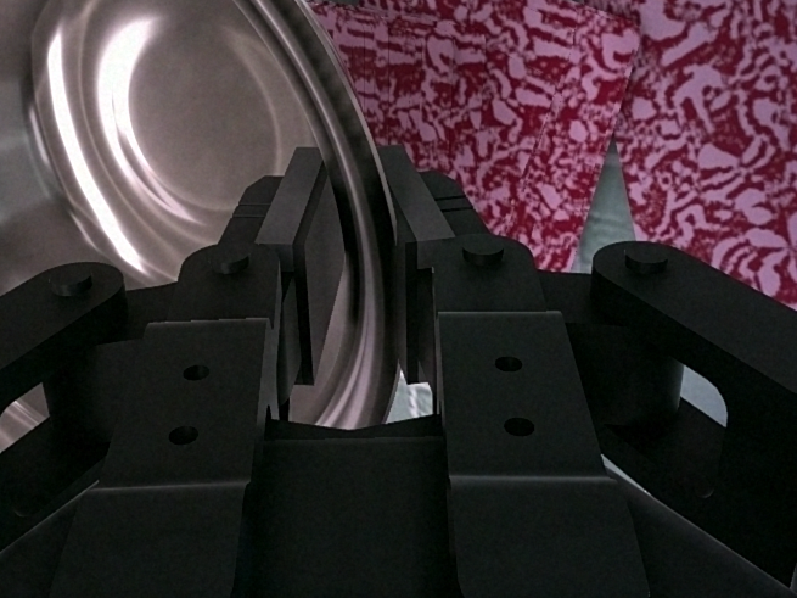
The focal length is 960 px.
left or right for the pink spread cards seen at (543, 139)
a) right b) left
a)
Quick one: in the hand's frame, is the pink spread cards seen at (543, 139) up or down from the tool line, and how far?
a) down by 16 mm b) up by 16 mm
a)
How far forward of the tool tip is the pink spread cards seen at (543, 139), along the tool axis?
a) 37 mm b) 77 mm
b)
